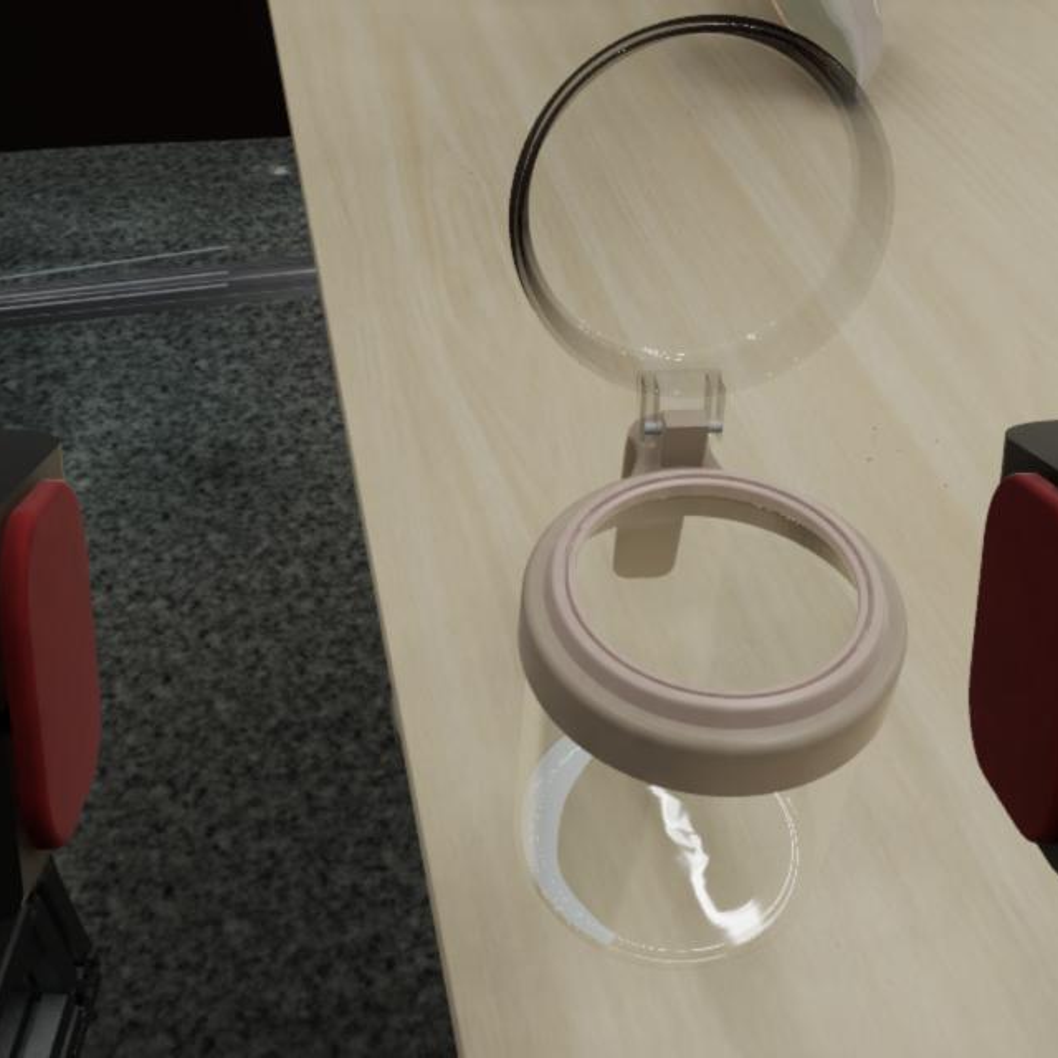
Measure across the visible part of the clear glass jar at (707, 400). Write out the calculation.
Actual size ~ 20.4 cm
Endpoints: (704, 15), (712, 968)
Size in the image = sqrt((712 - 704)**2 + (968 - 15)**2) = 953 px
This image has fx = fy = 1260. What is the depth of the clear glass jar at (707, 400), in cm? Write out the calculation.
Distance = focal length * actual size / size in the image = 1260 * 20.4 / 953 = 27.0 cm
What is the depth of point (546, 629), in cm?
25.2
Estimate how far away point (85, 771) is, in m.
0.135
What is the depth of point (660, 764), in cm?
23.8
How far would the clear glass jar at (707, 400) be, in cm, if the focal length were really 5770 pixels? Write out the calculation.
Distance = focal length * actual size / size in the image = 5770 * 20.4 / 953 = 123.5 cm
